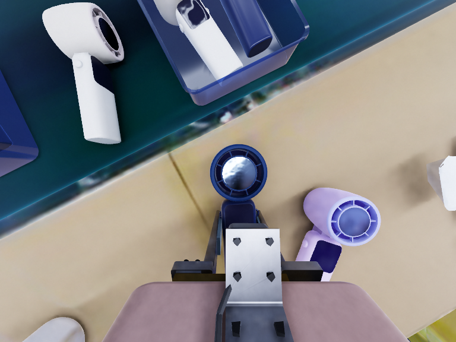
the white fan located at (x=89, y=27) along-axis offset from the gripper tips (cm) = 5.3
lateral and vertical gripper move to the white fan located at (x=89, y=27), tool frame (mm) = left by 169, then up by 214
